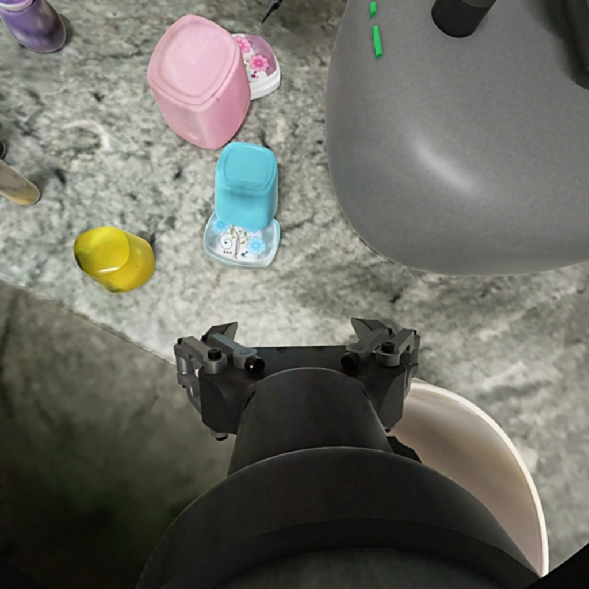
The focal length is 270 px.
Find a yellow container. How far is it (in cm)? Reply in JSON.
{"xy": [119, 267], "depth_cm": 40.1}
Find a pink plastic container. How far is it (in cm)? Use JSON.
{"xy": [196, 51], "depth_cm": 43.9}
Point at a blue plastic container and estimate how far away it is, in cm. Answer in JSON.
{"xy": [243, 171], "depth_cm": 43.6}
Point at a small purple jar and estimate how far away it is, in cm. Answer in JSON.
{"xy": [39, 33], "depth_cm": 48.9}
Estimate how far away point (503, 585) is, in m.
0.035
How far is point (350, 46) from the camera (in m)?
0.373
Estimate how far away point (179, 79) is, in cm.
43.6
